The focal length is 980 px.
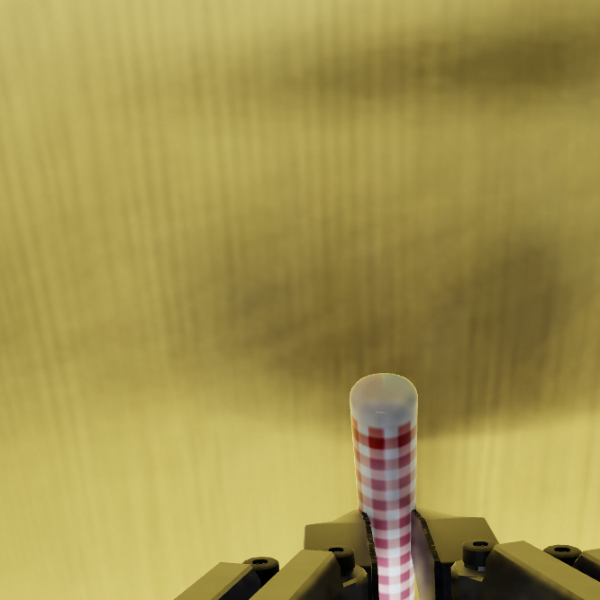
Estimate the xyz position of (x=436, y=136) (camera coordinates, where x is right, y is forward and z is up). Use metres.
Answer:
(0.032, 0.231, 0.038)

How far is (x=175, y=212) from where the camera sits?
24.0 cm

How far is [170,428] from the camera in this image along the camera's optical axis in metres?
0.27

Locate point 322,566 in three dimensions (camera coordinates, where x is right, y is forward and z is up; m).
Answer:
(0.003, 0.148, -0.040)

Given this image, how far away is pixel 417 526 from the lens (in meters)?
0.20

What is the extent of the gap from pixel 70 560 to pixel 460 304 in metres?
0.14

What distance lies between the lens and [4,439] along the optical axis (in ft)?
0.90

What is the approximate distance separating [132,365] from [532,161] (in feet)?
0.38

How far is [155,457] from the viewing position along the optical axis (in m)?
0.28

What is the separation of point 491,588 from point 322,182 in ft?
0.37

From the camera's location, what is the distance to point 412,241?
244 mm

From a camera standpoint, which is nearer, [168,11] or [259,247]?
[168,11]

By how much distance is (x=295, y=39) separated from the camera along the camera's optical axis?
220 mm

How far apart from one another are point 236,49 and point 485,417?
0.12 m

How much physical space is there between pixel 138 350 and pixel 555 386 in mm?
112

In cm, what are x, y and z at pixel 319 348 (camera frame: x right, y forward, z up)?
(0.5, 25.9, -1.3)

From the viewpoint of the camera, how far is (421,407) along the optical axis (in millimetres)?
269

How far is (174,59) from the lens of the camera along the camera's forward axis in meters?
0.22

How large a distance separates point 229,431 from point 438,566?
0.366 ft

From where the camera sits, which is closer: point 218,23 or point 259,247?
point 218,23
